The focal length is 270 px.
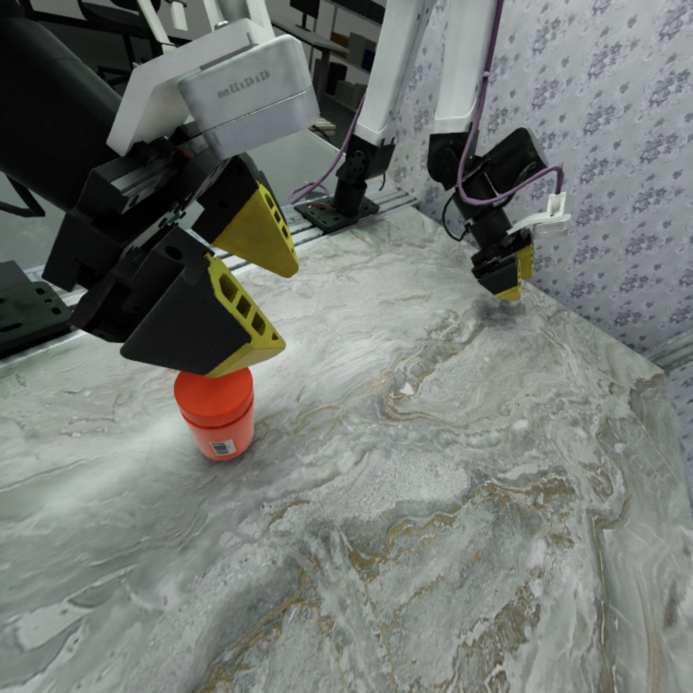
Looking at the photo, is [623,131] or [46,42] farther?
[623,131]

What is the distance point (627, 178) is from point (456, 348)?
51.1 centimetres

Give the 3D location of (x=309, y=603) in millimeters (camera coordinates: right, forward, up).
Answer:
(-30, 215, -207)

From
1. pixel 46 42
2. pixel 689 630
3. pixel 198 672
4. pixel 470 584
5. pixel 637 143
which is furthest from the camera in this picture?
pixel 637 143

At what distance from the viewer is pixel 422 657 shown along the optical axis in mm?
214

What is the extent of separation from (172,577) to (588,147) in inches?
36.02

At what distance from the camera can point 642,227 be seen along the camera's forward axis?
54.9cm

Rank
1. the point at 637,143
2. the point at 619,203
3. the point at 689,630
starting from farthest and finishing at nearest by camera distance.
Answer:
1. the point at 619,203
2. the point at 637,143
3. the point at 689,630

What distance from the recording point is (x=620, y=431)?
0.436 metres

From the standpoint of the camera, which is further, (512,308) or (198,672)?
(512,308)

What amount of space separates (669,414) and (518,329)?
0.313 m

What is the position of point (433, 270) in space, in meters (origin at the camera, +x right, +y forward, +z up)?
(0.189, 0.578, 0.166)

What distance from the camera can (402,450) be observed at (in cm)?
31.4

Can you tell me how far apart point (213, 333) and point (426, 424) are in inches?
11.85

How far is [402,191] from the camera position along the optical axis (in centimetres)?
80.4

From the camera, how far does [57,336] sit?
0.945 ft

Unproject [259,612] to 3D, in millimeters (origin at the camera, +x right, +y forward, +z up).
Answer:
(-67, 205, -204)

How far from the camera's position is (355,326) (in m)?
0.414

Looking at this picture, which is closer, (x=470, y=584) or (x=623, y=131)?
(x=470, y=584)

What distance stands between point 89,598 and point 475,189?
2.039 feet

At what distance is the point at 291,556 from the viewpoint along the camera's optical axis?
0.752 feet

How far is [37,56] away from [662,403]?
0.862 metres

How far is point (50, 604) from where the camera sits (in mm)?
180
